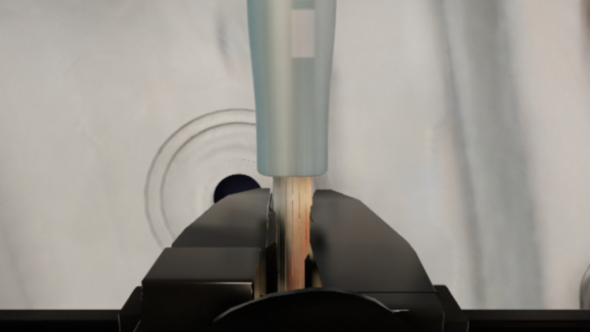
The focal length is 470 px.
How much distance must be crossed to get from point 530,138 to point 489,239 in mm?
56

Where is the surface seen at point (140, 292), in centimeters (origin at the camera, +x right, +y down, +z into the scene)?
(-2.3, 1.9, 7.1)

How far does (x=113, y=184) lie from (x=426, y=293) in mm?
141

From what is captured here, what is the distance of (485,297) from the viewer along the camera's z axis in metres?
0.172

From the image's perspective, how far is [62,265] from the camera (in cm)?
18.1

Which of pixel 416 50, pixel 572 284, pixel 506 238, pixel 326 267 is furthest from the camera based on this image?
pixel 416 50

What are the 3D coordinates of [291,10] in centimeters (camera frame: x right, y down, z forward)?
(-0.1, -2.7, 8.1)

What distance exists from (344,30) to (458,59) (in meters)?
0.038

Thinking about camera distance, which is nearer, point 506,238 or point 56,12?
point 506,238

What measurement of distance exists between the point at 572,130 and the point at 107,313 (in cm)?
10.1

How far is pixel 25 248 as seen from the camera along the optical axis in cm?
17.6

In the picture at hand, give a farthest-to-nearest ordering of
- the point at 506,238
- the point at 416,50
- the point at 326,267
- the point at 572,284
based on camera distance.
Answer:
the point at 416,50 > the point at 506,238 > the point at 572,284 > the point at 326,267

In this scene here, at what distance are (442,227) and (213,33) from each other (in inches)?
4.22

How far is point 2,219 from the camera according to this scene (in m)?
0.169

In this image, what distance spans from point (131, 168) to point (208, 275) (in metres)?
0.122

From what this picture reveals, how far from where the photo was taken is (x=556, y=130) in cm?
10.5

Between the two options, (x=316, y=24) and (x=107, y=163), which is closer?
(x=316, y=24)

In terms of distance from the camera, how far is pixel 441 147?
16.6cm

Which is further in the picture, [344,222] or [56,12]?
[56,12]

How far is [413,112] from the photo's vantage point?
0.537 ft

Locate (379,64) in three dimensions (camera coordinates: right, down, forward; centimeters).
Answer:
(2.9, -3.5, 16.0)

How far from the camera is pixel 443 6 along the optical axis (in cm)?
14.9

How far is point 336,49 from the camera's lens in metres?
0.160
